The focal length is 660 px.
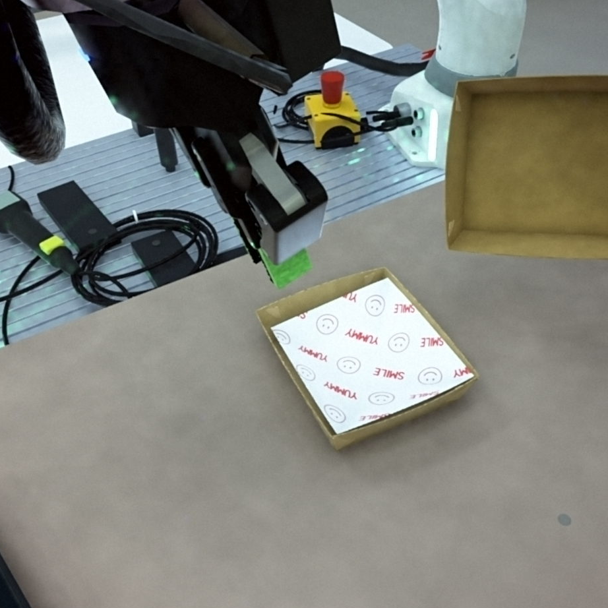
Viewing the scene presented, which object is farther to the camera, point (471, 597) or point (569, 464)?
point (569, 464)

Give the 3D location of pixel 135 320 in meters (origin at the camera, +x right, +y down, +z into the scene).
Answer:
(-0.152, 0.015, 0.590)

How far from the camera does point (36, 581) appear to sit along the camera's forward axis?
42.0 cm

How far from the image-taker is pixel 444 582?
0.416m

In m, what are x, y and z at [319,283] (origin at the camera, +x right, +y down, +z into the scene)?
(0.015, -0.019, 0.620)

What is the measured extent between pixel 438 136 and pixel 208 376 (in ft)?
1.895

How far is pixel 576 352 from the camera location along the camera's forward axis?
1.815 ft

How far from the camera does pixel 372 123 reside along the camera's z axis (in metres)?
1.076

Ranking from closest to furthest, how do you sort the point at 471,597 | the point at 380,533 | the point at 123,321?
1. the point at 471,597
2. the point at 380,533
3. the point at 123,321

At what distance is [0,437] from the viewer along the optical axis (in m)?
0.501

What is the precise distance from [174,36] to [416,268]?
48.9 cm

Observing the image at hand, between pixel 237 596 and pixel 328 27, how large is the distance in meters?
0.334

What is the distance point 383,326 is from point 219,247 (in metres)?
0.361

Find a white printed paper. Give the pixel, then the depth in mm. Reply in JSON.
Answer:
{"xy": [388, 345], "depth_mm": 554}

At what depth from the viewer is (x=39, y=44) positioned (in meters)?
0.337

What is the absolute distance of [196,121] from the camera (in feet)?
0.824

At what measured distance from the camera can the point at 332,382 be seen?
527mm
